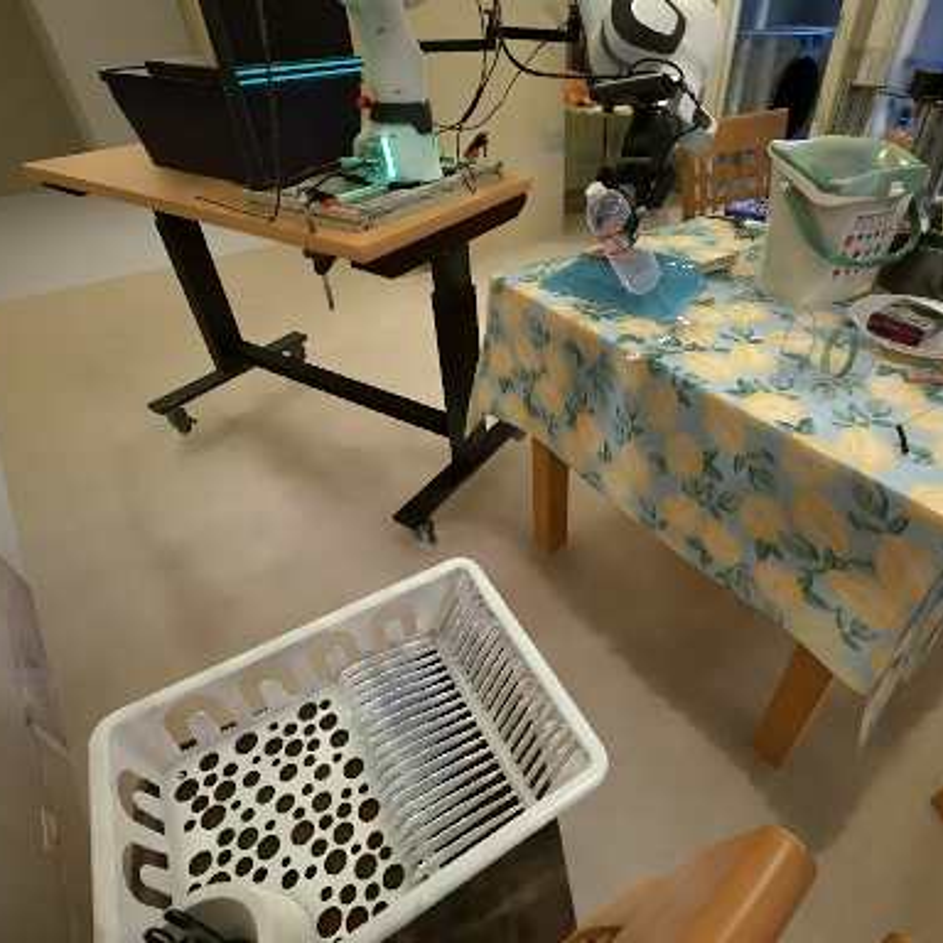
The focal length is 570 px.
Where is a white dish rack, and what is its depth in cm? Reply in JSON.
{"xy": [376, 691], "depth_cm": 72.6}
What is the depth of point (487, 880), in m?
0.601
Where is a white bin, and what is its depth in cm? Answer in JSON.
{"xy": [858, 182], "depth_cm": 86.4}
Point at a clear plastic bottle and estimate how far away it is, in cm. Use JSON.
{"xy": [632, 259], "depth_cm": 90.1}
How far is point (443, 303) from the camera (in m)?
1.347
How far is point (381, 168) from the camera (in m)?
1.199
